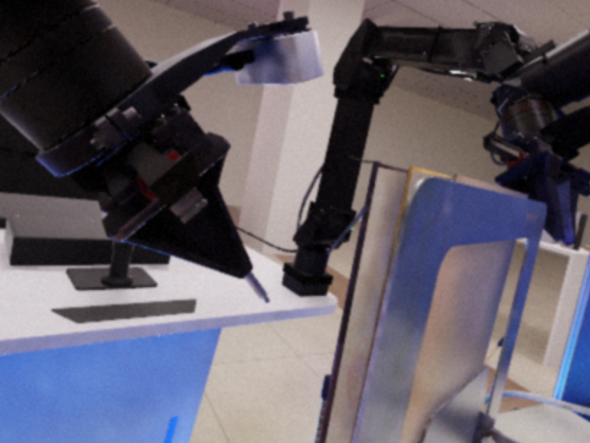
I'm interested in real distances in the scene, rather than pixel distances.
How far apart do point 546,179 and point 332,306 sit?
414 mm

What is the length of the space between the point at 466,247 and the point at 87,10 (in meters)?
0.201

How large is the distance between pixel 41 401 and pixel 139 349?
0.437 feet

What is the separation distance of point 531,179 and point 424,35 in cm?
27.7

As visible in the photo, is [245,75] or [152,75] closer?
[152,75]

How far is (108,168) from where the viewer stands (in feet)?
0.601

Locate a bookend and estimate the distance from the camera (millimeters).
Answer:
[446, 215], 174 millimeters

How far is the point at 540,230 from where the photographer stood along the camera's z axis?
1.130 feet

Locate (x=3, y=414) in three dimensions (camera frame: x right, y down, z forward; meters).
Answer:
(-0.377, 0.249, 0.572)

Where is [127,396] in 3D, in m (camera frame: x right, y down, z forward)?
(-0.257, 0.269, 0.670)

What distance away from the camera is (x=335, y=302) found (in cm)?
71.6

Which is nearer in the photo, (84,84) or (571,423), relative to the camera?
(84,84)

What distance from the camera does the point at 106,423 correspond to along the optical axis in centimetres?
66.0

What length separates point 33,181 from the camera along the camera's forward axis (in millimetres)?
1863

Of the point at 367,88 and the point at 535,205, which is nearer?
the point at 535,205

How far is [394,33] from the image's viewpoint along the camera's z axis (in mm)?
597

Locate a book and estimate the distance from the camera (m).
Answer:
(380, 191), 0.204 m

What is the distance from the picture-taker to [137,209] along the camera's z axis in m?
0.167

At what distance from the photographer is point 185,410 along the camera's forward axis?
741mm
